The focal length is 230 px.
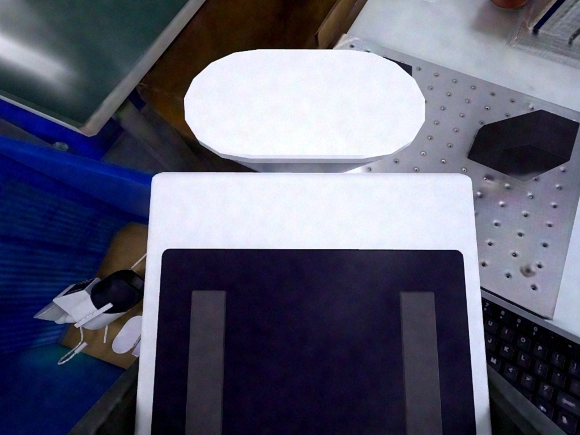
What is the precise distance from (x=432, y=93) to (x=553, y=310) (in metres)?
0.28

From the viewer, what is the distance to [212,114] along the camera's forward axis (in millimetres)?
94

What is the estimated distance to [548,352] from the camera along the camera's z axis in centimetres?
27.3

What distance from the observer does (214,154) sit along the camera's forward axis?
2.122 ft

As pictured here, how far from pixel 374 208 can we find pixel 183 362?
6.2 centimetres

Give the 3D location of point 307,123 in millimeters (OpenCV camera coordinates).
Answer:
(7, -38, 93)

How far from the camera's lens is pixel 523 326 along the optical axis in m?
0.28

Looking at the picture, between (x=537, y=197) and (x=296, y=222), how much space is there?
13.51 inches

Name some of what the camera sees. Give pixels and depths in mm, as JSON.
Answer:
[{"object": "black block", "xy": [532, 148], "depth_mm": 231}]

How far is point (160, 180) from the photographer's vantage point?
63 millimetres

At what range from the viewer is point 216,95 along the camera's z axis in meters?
0.10

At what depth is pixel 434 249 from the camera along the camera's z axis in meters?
0.06

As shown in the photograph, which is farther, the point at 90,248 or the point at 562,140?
the point at 90,248

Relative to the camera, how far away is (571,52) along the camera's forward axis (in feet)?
1.03

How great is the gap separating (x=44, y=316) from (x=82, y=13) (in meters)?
0.78

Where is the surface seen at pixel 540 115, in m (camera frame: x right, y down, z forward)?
(0.254, -0.104, 0.237)

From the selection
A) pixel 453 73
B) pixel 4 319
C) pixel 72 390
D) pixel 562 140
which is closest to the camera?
pixel 562 140

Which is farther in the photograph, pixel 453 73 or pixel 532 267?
pixel 453 73
